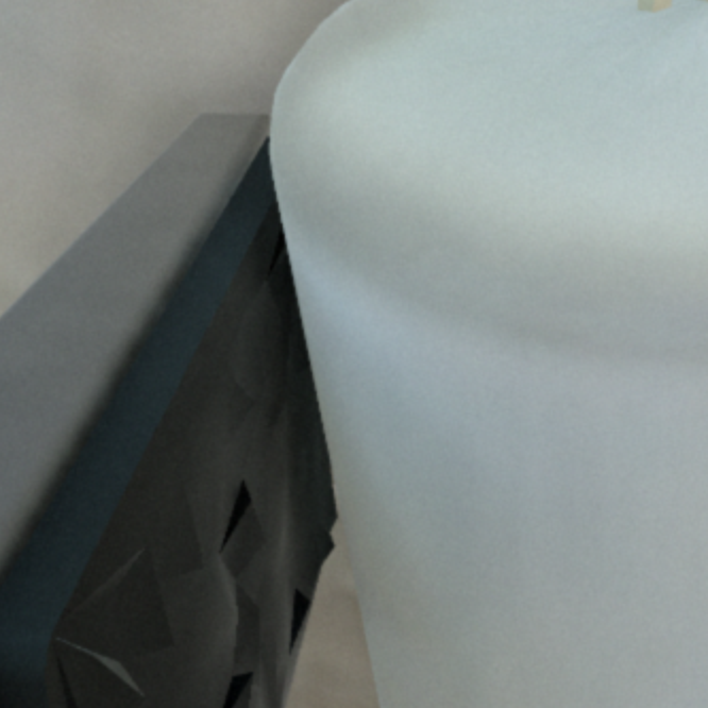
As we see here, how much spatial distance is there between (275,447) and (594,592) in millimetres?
16

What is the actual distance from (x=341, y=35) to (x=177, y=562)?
0.03m

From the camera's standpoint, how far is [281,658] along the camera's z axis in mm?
66

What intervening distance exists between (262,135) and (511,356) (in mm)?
28

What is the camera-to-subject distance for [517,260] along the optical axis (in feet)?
0.16

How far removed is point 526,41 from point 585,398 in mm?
17

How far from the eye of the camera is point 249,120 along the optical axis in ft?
0.24

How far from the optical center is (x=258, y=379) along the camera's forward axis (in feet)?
0.19

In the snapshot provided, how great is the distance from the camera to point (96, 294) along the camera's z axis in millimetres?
54

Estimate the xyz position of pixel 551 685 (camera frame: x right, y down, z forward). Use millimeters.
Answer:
(8, 14, 60)

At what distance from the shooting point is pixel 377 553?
0.212ft

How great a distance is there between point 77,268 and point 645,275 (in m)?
0.02

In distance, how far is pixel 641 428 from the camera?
49mm

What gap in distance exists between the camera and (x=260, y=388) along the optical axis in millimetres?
59

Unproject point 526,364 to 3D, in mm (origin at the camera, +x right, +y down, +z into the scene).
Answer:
(6, 0, 50)

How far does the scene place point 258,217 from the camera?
6.3 centimetres

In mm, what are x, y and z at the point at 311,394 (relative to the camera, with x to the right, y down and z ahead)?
(-2, 2, 74)
